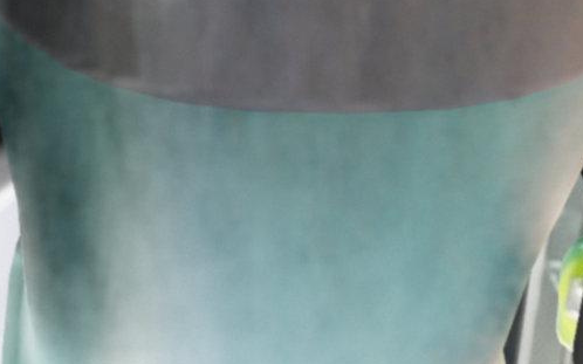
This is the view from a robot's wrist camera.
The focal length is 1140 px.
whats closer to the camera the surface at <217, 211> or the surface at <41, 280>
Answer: The surface at <217, 211>
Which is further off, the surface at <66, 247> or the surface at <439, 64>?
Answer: The surface at <66, 247>
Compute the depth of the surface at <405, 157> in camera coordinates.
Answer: Roughly 80 millimetres
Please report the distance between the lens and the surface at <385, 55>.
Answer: Roughly 72 millimetres
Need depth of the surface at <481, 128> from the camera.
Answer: Roughly 80 millimetres
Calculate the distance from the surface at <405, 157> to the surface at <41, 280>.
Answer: Roughly 45 millimetres
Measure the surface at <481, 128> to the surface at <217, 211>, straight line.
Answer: Roughly 20 millimetres
